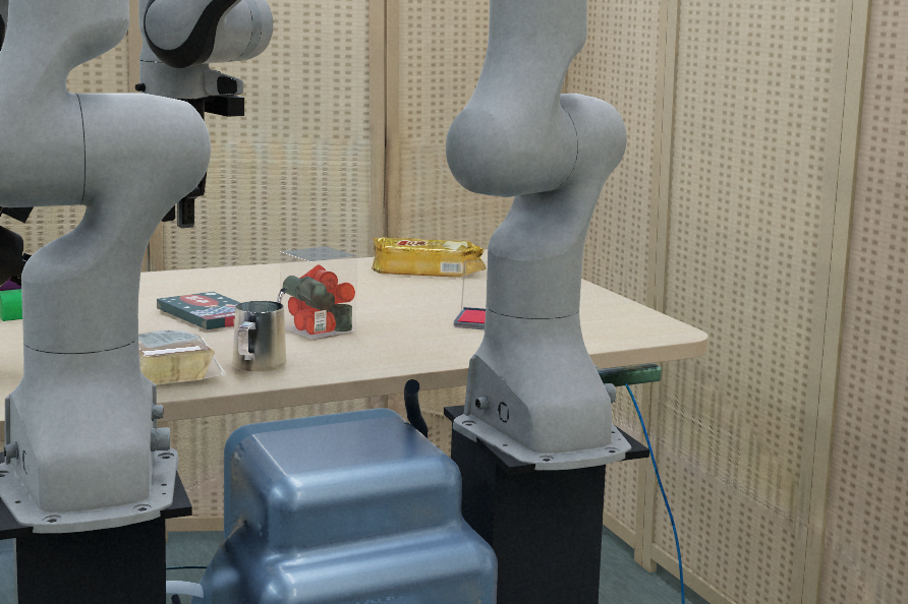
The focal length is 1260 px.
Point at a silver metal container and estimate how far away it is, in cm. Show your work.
Location: (257, 324)
Opposite edges: (234, 329), (284, 329)
Span in pixels = 284 − 234 = 50 px
True span ≈ 6.5 cm
Depth = focal length × true span / span in pixels = 1260 × 6.5 / 50 = 163.8 cm
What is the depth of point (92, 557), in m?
1.24
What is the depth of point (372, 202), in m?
2.69
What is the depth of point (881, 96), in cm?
203.6
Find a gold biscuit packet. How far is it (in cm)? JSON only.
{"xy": [411, 249], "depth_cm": 221.5}
